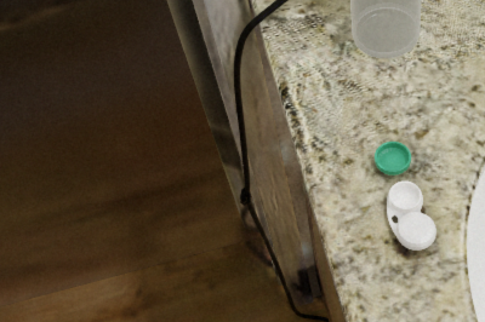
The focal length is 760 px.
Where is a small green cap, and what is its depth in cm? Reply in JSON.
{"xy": [395, 154], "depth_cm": 67.0}
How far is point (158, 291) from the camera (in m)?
1.612
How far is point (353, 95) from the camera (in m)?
0.716
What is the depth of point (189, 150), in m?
1.811
